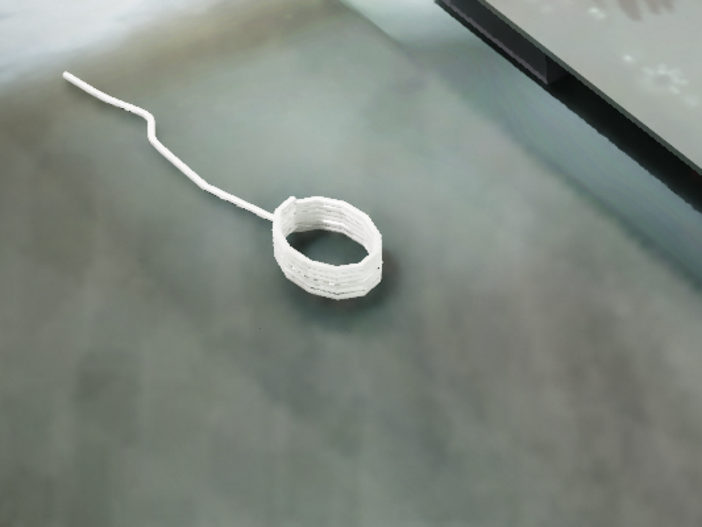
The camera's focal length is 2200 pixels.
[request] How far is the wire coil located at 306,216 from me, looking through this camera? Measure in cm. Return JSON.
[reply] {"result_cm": 39.1}
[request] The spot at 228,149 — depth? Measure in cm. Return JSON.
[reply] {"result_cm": 41.4}
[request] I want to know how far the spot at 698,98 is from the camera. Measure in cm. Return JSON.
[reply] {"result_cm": 39.1}
